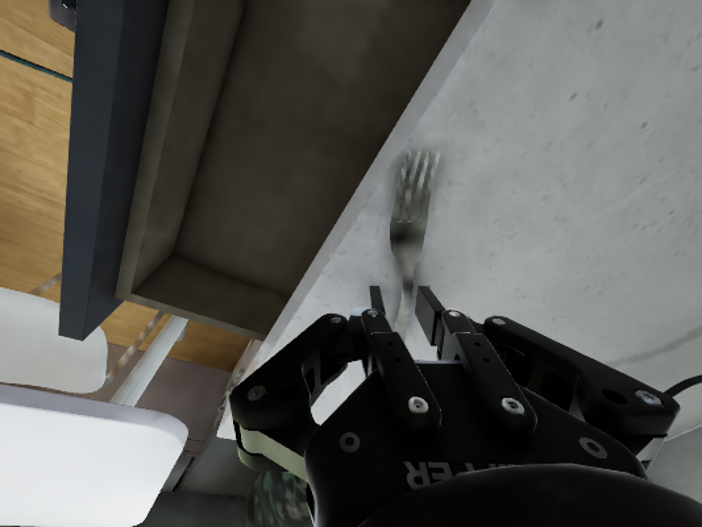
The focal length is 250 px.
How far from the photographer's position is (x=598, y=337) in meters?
0.23

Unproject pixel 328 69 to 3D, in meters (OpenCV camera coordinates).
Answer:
(-0.021, -0.182, 0.230)

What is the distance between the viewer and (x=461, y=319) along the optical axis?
0.383ft

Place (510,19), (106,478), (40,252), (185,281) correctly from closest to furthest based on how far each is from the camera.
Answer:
(510,19)
(185,281)
(106,478)
(40,252)

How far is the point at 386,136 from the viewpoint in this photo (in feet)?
0.87

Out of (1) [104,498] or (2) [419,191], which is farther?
(1) [104,498]

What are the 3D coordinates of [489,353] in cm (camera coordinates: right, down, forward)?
(4.8, 3.1, 8.7)

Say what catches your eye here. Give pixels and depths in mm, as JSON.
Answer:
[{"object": "fork", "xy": [402, 249], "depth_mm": 156}]

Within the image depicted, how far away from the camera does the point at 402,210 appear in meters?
0.15

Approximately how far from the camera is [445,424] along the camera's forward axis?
68 mm

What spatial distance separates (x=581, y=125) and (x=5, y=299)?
0.93 metres

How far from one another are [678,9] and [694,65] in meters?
0.03

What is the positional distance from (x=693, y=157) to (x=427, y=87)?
0.542 ft

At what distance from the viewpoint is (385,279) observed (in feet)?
0.57

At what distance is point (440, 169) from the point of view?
0.445 ft

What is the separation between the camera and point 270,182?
0.28m

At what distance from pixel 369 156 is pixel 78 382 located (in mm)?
1059

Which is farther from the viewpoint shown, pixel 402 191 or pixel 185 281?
pixel 185 281
